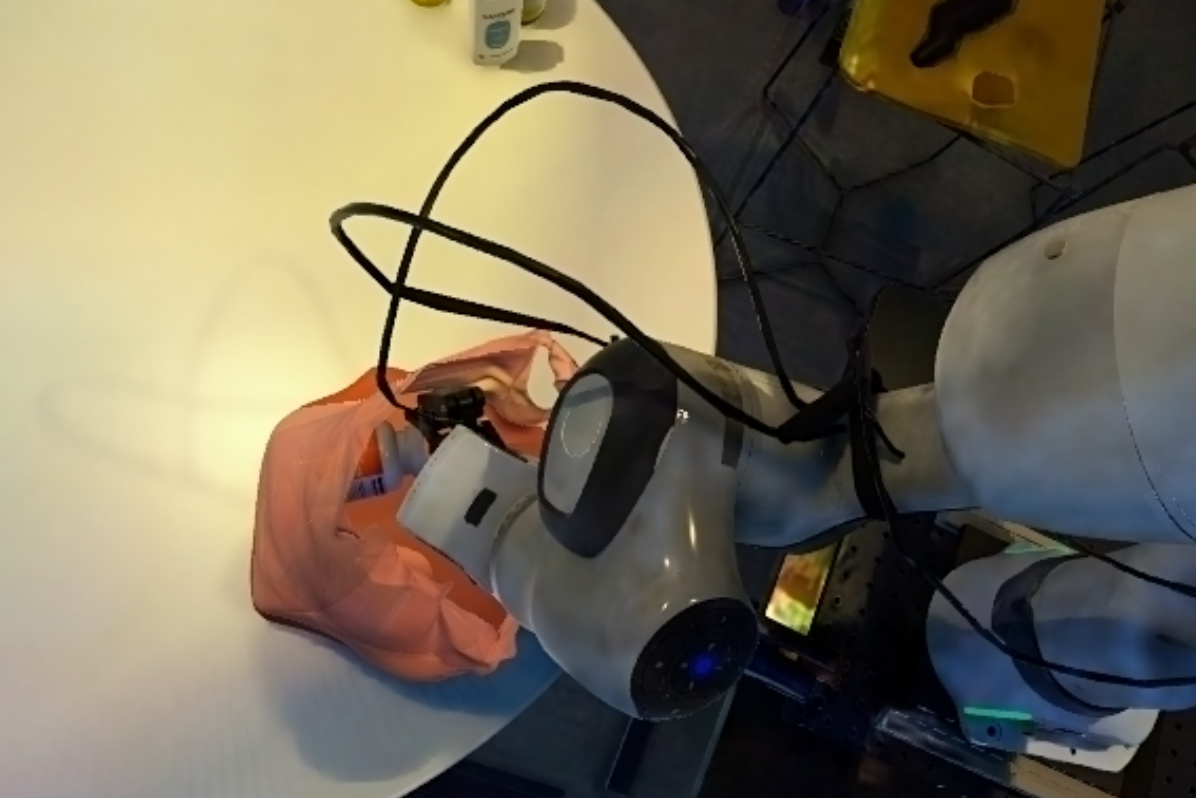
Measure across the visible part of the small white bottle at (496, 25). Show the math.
True span ≈ 4.7 cm
Edges: (468, 25), (521, 25)
Span in the image = 521 − 468 = 53 px
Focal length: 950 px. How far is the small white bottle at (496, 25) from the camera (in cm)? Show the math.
Depth = focal length × true span ÷ span in the image = 950 × 4.7 ÷ 53 = 84.2 cm
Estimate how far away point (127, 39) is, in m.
0.800
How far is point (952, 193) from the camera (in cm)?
225.6
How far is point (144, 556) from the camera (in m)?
0.690
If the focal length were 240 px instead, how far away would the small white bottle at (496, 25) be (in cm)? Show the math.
Depth = focal length × true span ÷ span in the image = 240 × 4.7 ÷ 53 = 21.3 cm
